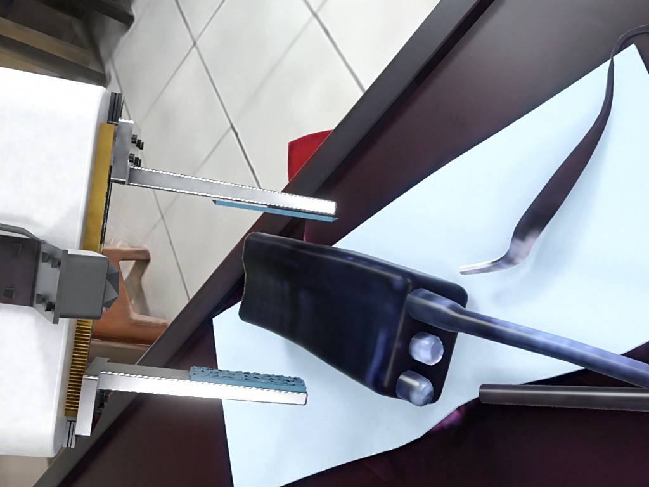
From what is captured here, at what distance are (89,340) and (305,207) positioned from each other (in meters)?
0.11

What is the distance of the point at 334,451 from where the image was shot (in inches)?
13.67

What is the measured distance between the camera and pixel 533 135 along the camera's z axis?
30.0 centimetres

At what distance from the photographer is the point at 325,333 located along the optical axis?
1.032ft

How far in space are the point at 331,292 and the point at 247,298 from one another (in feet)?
0.23

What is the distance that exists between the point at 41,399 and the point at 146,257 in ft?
6.51

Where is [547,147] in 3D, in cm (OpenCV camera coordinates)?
(9.3, -4.0, 29.4)

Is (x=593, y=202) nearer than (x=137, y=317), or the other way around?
(x=593, y=202)

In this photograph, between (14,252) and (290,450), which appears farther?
(290,450)

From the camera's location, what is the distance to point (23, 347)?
0.29 meters

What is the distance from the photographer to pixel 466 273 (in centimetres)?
29.4

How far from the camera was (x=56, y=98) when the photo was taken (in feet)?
0.94

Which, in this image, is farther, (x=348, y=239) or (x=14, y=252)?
(x=348, y=239)

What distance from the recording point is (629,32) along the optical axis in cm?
27.9

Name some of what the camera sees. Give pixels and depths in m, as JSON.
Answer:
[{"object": "black walkie talkie", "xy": [366, 328], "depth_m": 0.293}]

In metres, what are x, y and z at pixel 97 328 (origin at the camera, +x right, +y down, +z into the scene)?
(-0.622, 0.232, 1.942)

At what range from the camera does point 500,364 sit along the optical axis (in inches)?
11.47

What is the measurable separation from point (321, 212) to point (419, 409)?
9.8cm
